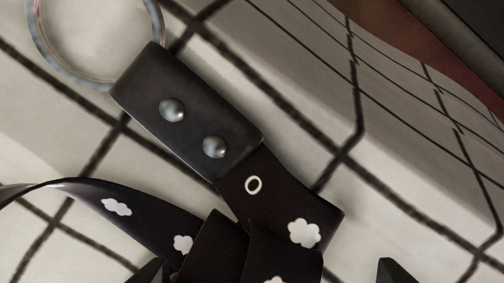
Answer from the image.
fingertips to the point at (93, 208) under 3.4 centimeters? no
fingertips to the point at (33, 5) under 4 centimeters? no
